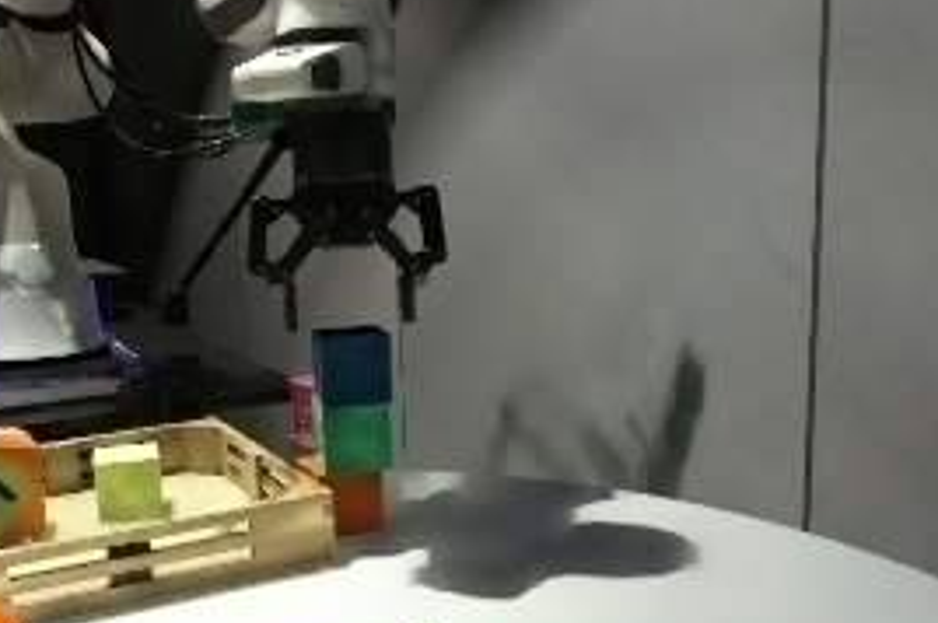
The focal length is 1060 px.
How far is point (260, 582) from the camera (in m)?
0.752
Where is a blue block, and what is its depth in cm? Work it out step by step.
Position in the image: (351, 372)
Edges: (311, 367), (392, 367)
Size in pixels = 392 − 311 = 81 px
True size ≈ 6.5 cm
Distance = focal length × true size ÷ size in pixels = 1060 × 6.5 ÷ 81 = 85.1 cm
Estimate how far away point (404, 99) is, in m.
2.362
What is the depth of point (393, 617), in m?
0.682
